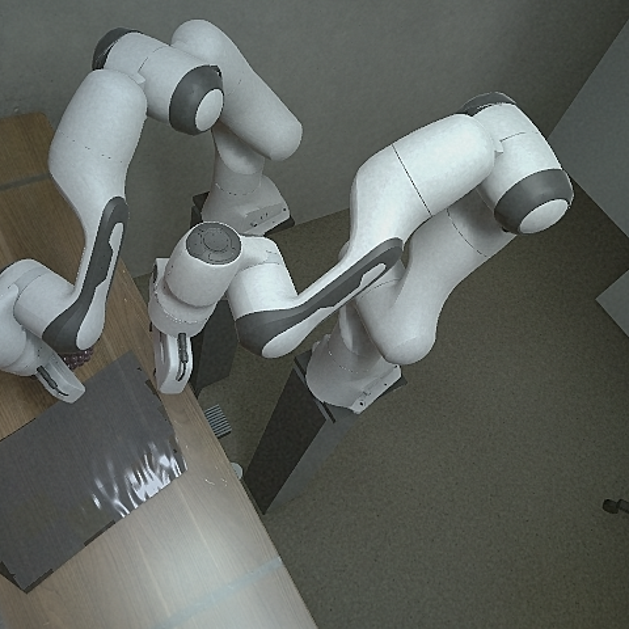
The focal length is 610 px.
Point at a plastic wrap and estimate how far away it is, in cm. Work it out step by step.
Position in the image: (32, 498)
Endpoints: (27, 422), (99, 534)
Size in pixels = √((99 - 27)² + (534 - 422)²) = 133 px
Physical size ≈ 26.0 cm
Distance = focal length × physical size / size in pixels = 610 × 26.0 / 133 = 119.2 cm
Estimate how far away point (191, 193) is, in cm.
218.3
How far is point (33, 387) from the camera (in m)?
1.225
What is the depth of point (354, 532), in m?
2.081
